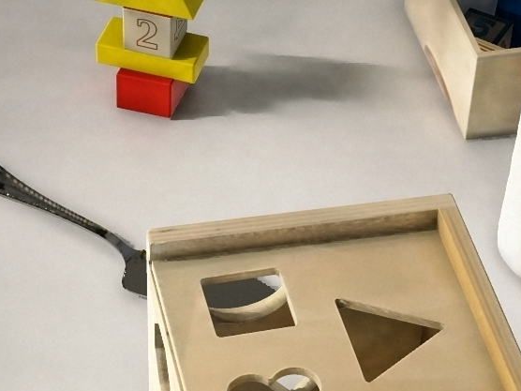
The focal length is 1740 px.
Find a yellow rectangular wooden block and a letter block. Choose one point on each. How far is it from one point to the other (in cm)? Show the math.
Yellow rectangular wooden block: pixel (190, 43), depth: about 101.3 cm
Letter block: pixel (147, 24), depth: about 98.8 cm
Offset in the image plane: about 2.4 cm
Depth offset = 101.3 - 98.8 = 2.5 cm
Total distance = sqrt(offset in the image plane^2 + depth offset^2) = sqrt(2.4^2 + 2.5^2) = 3.5 cm
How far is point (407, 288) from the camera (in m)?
0.75
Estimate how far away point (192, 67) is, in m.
1.00
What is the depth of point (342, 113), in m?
1.04
